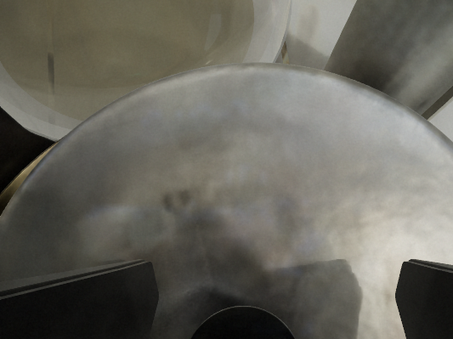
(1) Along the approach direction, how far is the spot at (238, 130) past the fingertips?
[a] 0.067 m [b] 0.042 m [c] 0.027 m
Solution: [b]
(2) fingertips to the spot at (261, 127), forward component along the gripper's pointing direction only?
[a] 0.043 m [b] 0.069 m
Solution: [a]
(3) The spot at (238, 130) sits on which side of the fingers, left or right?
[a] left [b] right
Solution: [a]
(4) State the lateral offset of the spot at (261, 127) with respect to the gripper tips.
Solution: 0.004 m left
